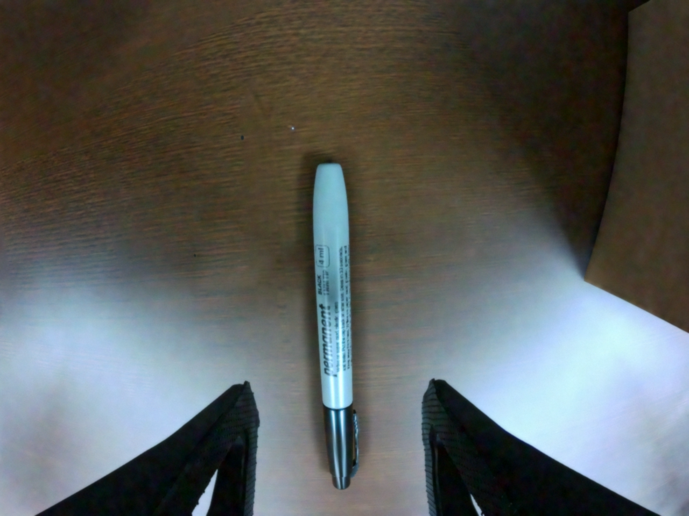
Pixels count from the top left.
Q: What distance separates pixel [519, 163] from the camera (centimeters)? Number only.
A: 11.4
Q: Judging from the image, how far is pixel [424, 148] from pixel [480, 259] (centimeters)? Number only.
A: 4.5
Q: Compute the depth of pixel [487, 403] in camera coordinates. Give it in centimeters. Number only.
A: 13.4
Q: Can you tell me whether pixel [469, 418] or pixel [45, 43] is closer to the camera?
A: pixel [469, 418]
